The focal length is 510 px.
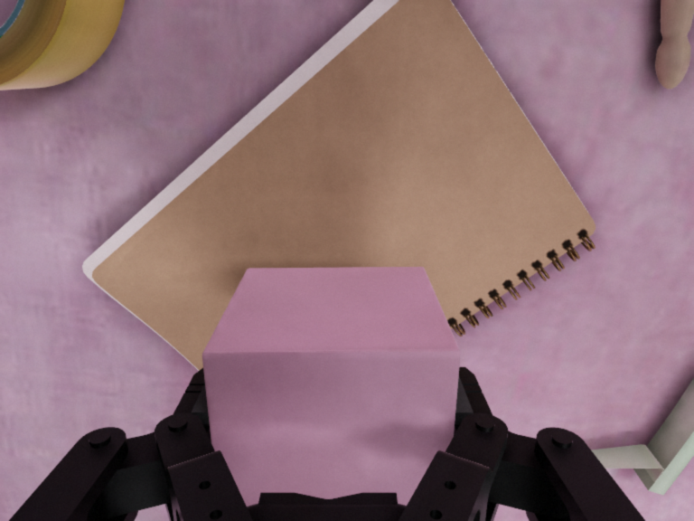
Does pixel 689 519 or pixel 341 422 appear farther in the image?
pixel 689 519

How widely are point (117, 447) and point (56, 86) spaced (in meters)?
0.185

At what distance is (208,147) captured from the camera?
0.804 feet

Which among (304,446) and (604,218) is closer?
(304,446)

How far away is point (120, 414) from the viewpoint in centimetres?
30.1

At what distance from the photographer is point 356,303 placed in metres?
0.164

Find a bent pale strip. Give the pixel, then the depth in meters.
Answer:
(612, 459), 0.291 meters

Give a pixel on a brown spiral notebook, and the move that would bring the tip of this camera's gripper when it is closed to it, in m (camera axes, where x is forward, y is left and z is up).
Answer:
[413,116], offset (0.047, -0.034, 0.105)

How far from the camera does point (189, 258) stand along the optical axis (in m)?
0.249

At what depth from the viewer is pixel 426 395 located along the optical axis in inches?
5.47

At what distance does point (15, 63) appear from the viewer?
0.189m

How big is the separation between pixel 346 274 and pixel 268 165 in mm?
78

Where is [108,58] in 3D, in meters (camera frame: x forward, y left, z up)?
(0.232, 0.109, 0.092)

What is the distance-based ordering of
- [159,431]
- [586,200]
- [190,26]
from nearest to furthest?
[159,431] < [190,26] < [586,200]

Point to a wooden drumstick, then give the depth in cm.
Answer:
(673, 60), 21.4 cm

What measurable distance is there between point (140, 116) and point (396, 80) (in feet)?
0.397

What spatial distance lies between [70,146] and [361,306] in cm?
17.7

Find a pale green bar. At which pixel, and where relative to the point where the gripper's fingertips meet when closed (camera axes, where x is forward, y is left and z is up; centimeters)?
[673,457], offset (9.7, -18.2, -6.6)

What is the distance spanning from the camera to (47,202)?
0.257 m

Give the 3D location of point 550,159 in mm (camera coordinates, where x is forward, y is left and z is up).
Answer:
(233, -93, 46)

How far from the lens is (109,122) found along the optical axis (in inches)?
9.53
